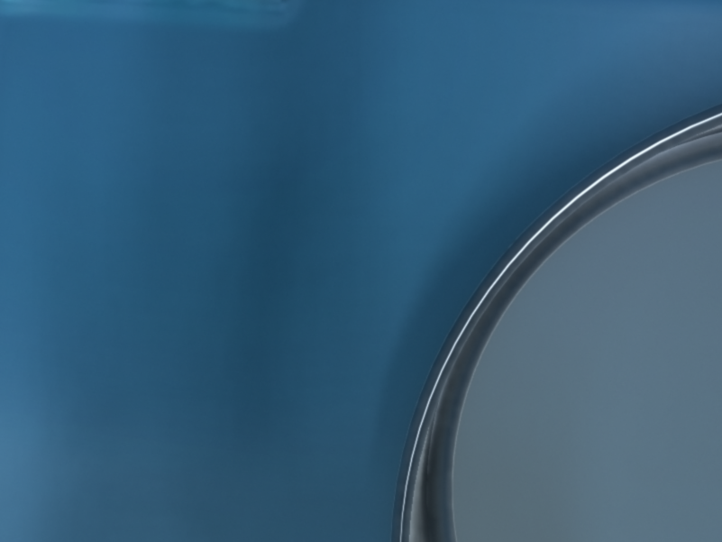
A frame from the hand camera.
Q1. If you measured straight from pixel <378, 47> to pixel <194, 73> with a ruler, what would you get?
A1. ~3.7 cm

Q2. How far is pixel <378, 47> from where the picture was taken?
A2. ~17.9 cm

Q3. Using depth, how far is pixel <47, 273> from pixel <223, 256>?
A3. ~3.7 cm

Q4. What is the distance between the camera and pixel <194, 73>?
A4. ~18.3 cm

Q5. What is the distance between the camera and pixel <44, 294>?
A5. ~19.0 cm

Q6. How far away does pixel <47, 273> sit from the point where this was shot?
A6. ~19.0 cm

